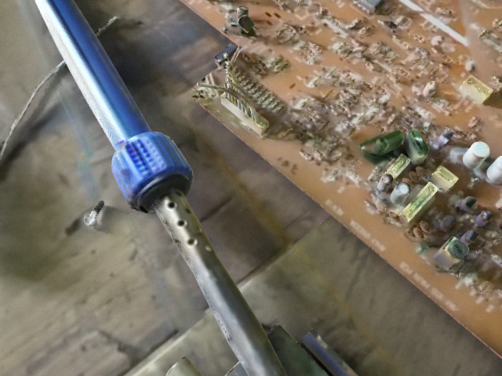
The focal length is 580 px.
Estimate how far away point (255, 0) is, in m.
0.25
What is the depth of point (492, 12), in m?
0.25
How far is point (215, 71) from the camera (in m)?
0.24
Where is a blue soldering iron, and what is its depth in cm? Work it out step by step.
Position in the image: (137, 174)
Edge pixels: (128, 205), (192, 170)
Apparent span = √((192 − 128)² + (205 − 170)²) = 73 px
Real span ≈ 2.5 cm
Depth = focal length × real span / apparent span = 580 × 2.5 / 73 = 19.9 cm
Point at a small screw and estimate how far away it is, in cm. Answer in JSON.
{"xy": [89, 222], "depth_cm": 21.4}
